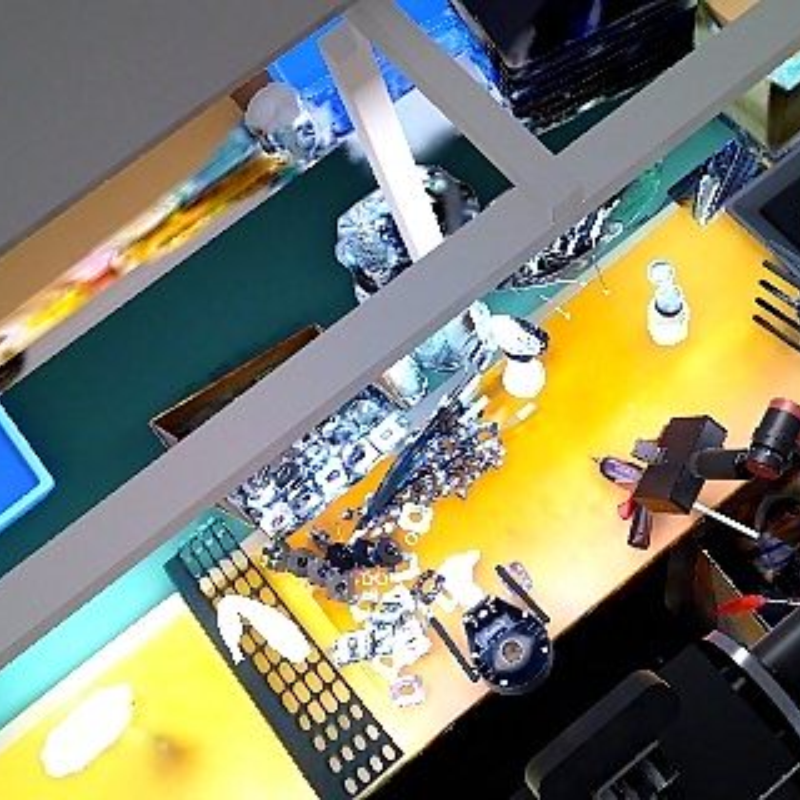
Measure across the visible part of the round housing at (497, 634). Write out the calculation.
Physical size: about 15.0 cm
Opposite edges: (474, 605), (538, 684)
Size in pixels = sqrt((538 - 474)^2 + (684 - 605)^2) = 102 px
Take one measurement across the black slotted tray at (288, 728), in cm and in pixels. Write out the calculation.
Physical size: about 12.8 cm
Opposite edges: (242, 689), (309, 637)
Size in pixels = sqrt((309 - 242)^2 + (689 - 637)^2) = 85 px
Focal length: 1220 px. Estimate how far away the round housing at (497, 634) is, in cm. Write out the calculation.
Depth = focal length * physical size / size in pixels = 1220 * 15.0 / 102 = 179.4 cm
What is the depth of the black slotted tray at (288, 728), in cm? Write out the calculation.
Depth = focal length * physical size / size in pixels = 1220 * 12.8 / 85 = 183.7 cm
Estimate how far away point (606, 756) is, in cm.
108.2
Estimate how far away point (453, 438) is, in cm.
197.2
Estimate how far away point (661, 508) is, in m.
1.75
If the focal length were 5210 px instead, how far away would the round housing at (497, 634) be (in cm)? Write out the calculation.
Depth = focal length * physical size / size in pixels = 5210 * 15.0 / 102 = 766.2 cm
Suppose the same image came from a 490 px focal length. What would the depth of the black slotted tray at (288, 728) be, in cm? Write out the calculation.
Depth = focal length * physical size / size in pixels = 490 * 12.8 / 85 = 73.8 cm
